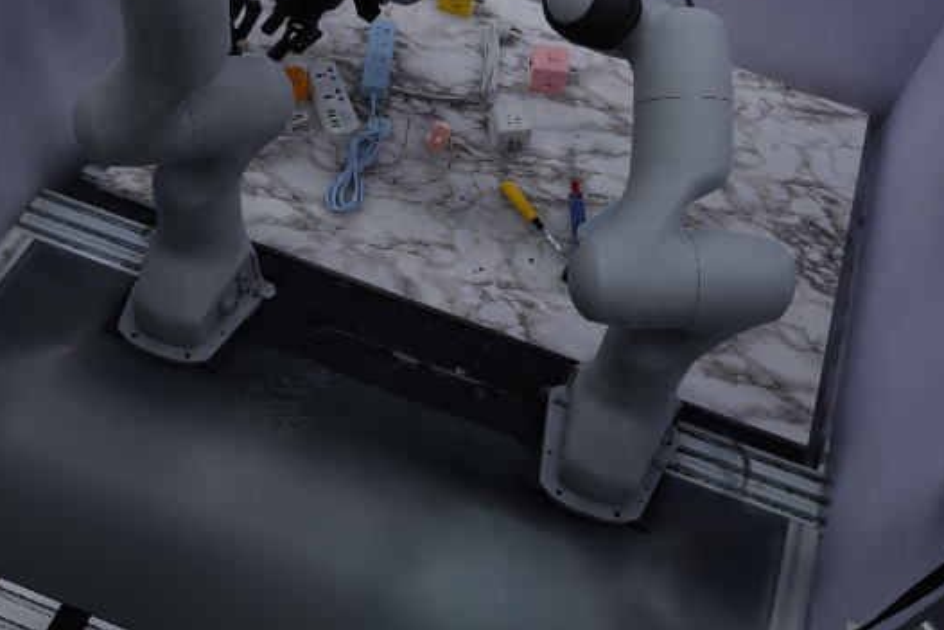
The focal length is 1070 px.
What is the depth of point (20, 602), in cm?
126.4
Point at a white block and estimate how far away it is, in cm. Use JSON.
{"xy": [341, 112], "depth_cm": 171.2}
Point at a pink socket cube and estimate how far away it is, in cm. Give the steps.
Position in the image: (541, 81)
Opposite edges: (550, 94), (555, 46)
Span in the image = sqrt((555 - 550)^2 + (94 - 46)^2) = 48 px
True span: about 7.9 cm
Distance from the camera = focal length * true span / span in the image = 1070 * 7.9 / 48 = 176.1 cm
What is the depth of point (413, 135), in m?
1.74
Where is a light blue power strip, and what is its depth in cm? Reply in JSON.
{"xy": [372, 81], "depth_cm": 174.7}
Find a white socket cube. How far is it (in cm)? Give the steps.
Position in the image: (512, 139)
Opposite edges: (510, 104), (510, 153)
Span in the image = 153 - 104 = 49 px
True span: about 8.0 cm
Distance from the camera = focal length * true span / span in the image = 1070 * 8.0 / 49 = 174.7 cm
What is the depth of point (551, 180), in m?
1.72
